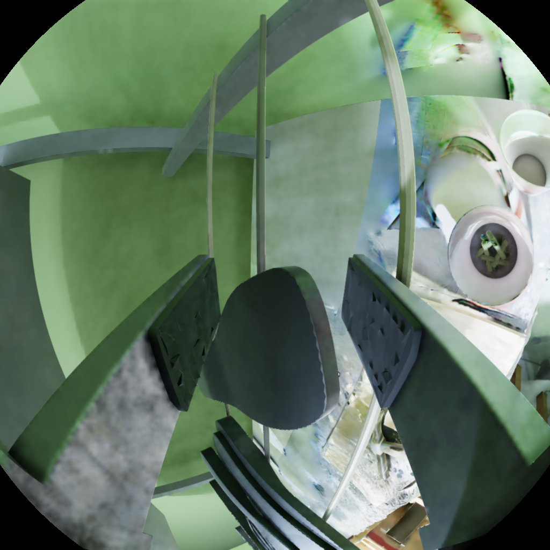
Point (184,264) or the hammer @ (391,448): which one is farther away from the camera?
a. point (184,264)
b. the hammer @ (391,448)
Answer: a.
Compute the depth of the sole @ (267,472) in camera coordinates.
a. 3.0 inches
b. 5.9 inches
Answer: b.
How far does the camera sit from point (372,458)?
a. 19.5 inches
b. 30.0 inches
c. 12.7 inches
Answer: c.
